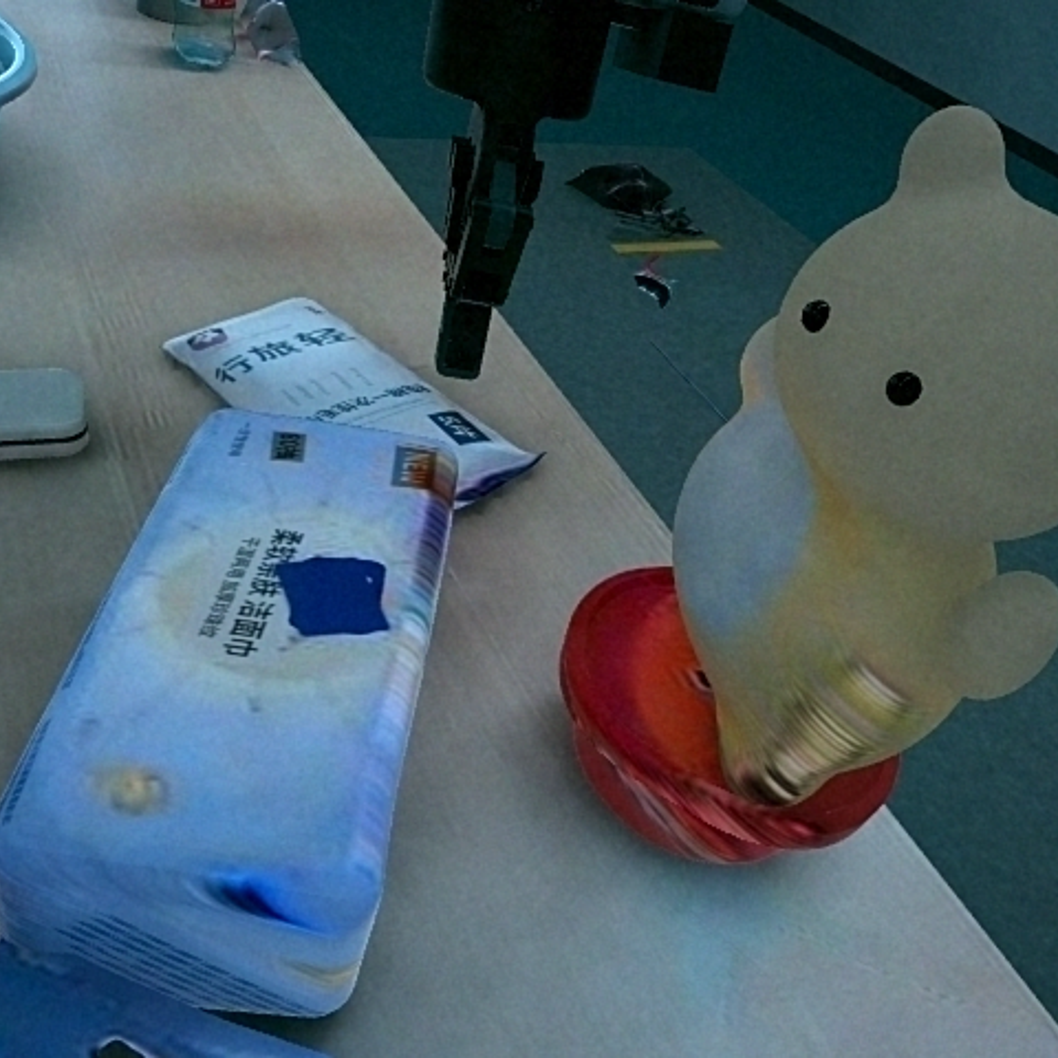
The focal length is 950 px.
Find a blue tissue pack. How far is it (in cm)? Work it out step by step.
Location: (281, 587)
Edge pixels: (136, 1048), (296, 416)
Apparent span = √((296 − 136)² + (1048 − 416)²) = 652 px
Physical span ≈ 20.2 cm
Distance = focal length × physical span ÷ apparent span = 950 × 20.2 ÷ 652 = 29.4 cm
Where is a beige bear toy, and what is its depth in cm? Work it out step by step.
Location: (849, 627)
Edge pixels: (740, 797), (1053, 213)
Apparent span = √((1053 − 740)² + (797 − 213)²) = 663 px
Physical span ≈ 18.3 cm
Distance = focal length × physical span ÷ apparent span = 950 × 18.3 ÷ 663 = 26.2 cm
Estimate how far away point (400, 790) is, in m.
0.34
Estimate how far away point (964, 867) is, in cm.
128.9
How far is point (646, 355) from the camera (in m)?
2.13
